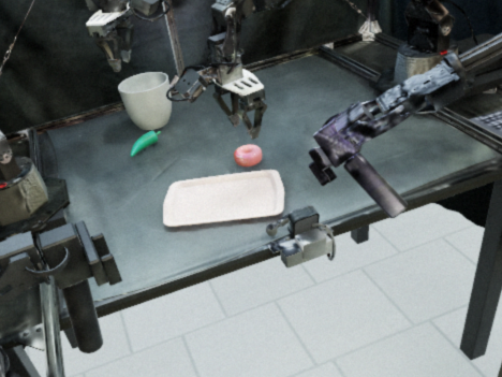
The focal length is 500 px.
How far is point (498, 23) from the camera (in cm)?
121.2
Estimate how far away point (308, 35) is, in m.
1.486
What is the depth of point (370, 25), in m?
1.501
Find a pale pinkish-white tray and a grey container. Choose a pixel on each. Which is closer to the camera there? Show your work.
Pale pinkish-white tray: pixel (232, 188), depth ~ 99.1 cm
Grey container: pixel (144, 103), depth ~ 119.3 cm
Compare the depths: 99.1 < 119.3
Closer: pale pinkish-white tray
